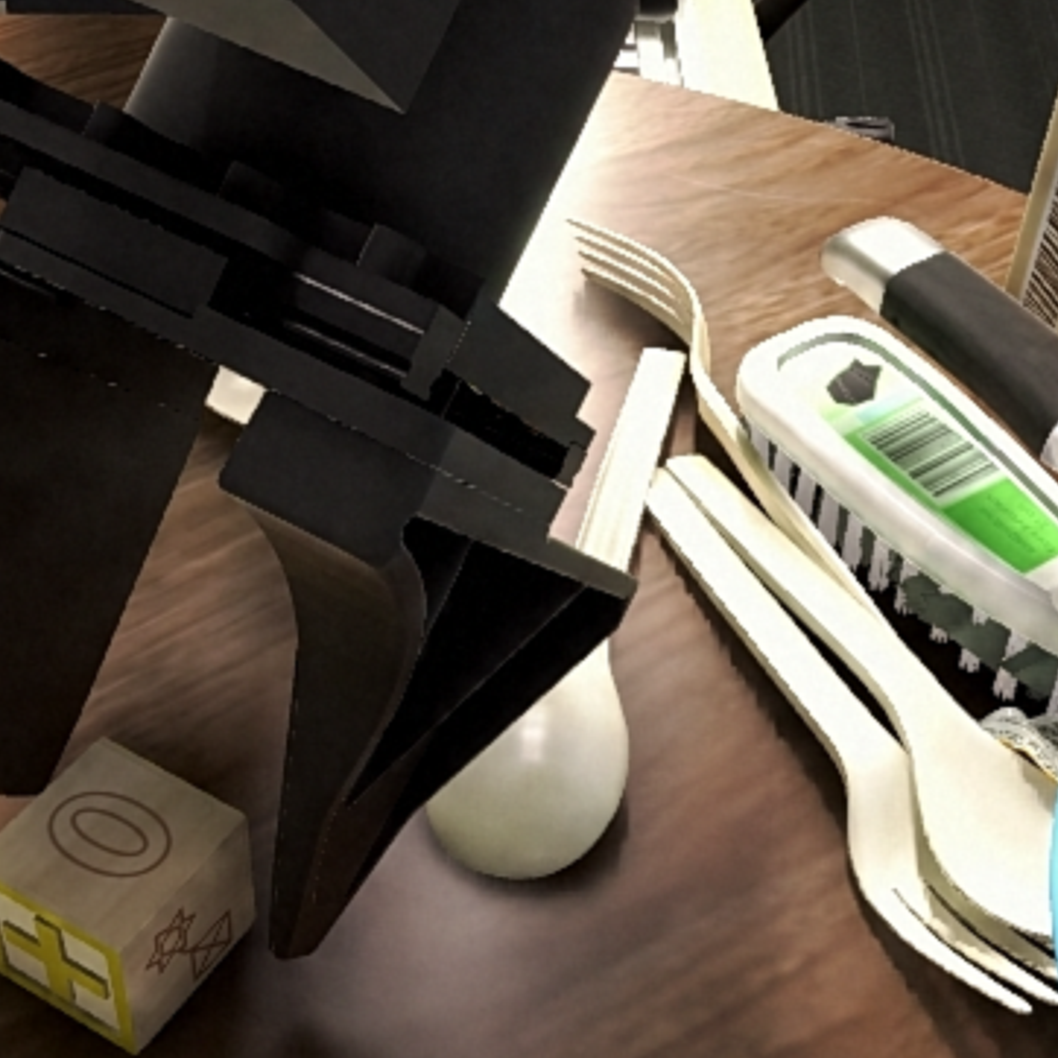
Let's figure out how wide the cube at <124, 889> is. (Unit: centimeters) Digits only.

4.0

Which of the spoon at <992, 787> and the fork at <749, 466> is at the front, depth-wise?

spoon

